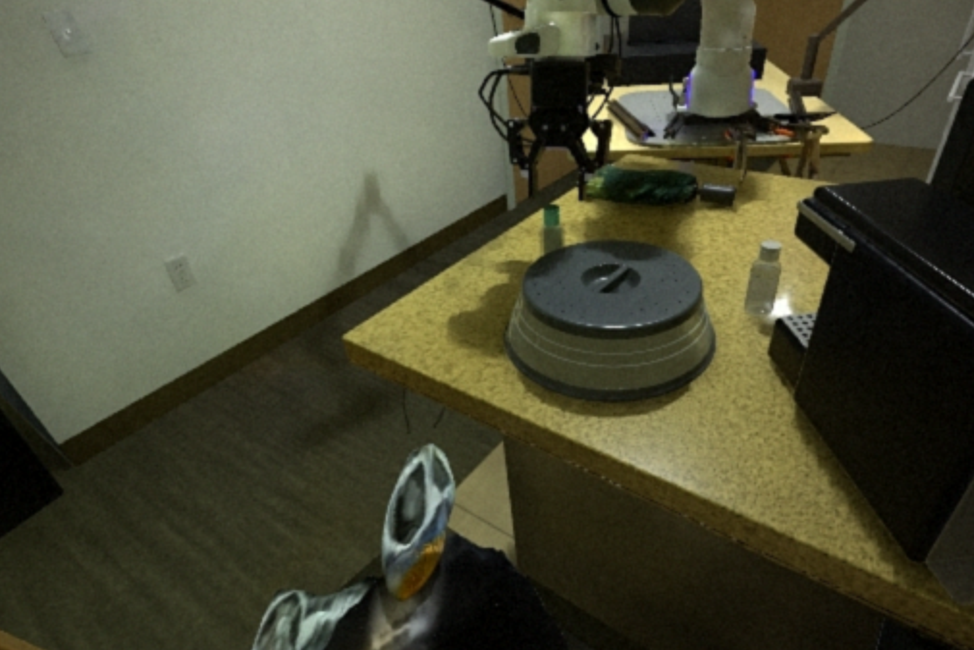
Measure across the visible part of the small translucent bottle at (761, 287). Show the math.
Physical size ≈ 7.2 cm
Edge pixels: (756, 316), (767, 262)
Size in the image = √((767 - 756)² + (316 - 262)²) = 55 px
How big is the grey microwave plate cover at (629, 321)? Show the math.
Physical size ≈ 23.4 cm
Edge pixels: (509, 321), (709, 321)
Size in the image = 709 - 509 = 200 px
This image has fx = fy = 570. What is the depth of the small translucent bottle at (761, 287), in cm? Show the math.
Distance from the camera = focal length · physical size / size in the image = 570 · 7.2 / 55 = 74.6 cm
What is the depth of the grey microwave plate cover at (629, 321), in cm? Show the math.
Distance from the camera = focal length · physical size / size in the image = 570 · 23.4 / 200 = 66.7 cm
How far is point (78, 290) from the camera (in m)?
1.665
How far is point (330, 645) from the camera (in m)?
0.518
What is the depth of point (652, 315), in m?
0.610
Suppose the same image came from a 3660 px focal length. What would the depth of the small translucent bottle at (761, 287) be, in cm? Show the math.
Distance from the camera = focal length · physical size / size in the image = 3660 · 7.2 / 55 = 479.1 cm
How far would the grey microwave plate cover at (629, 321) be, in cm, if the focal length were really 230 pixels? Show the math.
Distance from the camera = focal length · physical size / size in the image = 230 · 23.4 / 200 = 26.9 cm
